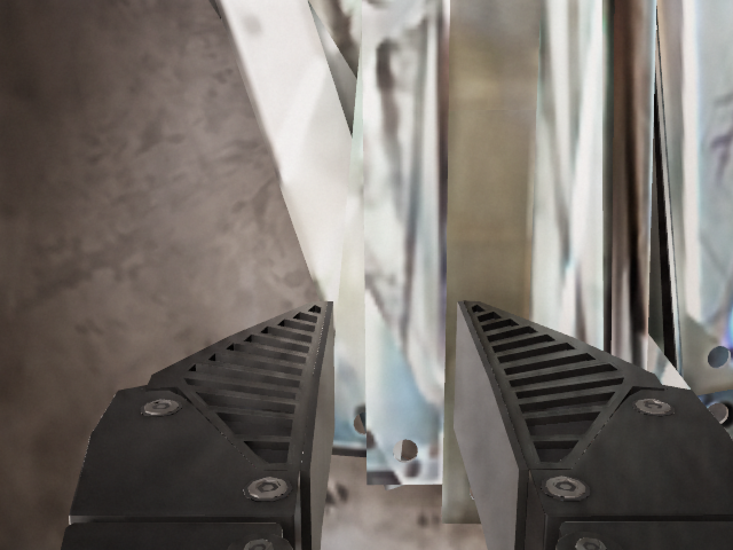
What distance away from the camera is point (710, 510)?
86 mm

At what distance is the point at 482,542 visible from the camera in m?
0.209

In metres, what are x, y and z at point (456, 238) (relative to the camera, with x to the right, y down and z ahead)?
(0.020, -0.008, 0.179)

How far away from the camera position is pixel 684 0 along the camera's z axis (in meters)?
0.180

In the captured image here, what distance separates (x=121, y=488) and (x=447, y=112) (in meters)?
0.111

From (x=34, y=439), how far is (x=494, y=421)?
11.8cm

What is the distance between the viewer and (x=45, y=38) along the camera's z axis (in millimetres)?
204

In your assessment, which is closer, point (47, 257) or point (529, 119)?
point (529, 119)

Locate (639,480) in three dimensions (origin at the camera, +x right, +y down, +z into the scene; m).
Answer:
(0.031, 0.024, 0.092)

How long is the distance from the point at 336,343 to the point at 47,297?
7.4 cm

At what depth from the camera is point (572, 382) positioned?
11.9cm

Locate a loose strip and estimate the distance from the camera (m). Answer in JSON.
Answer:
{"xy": [410, 315], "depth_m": 0.183}

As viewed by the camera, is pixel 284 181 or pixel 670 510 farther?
pixel 284 181

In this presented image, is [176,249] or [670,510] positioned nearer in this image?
[670,510]

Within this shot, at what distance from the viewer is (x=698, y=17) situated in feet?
0.594

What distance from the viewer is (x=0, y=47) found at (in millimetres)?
198

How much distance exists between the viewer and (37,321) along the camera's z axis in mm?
195

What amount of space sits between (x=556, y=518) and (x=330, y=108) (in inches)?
4.49
